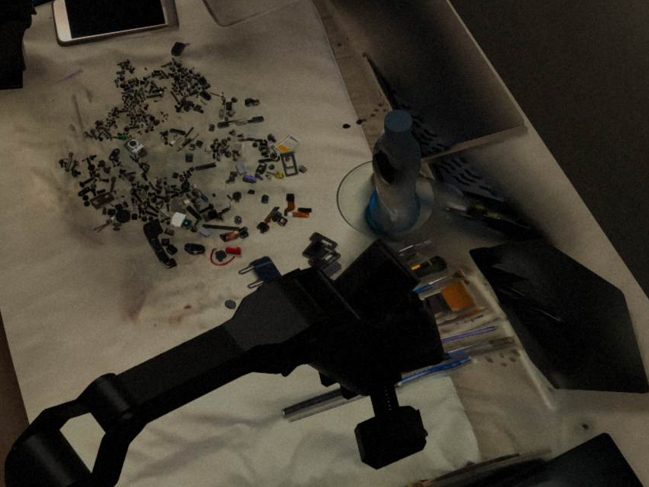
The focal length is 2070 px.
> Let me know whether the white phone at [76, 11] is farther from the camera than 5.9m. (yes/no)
No.
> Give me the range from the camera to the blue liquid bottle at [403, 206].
Maybe 2.32m.
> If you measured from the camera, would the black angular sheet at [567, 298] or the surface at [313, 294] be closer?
The closer one is the surface at [313, 294].
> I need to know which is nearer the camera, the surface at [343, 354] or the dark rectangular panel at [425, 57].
The surface at [343, 354] is in front.
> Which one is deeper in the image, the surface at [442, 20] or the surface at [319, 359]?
My answer is the surface at [442, 20].
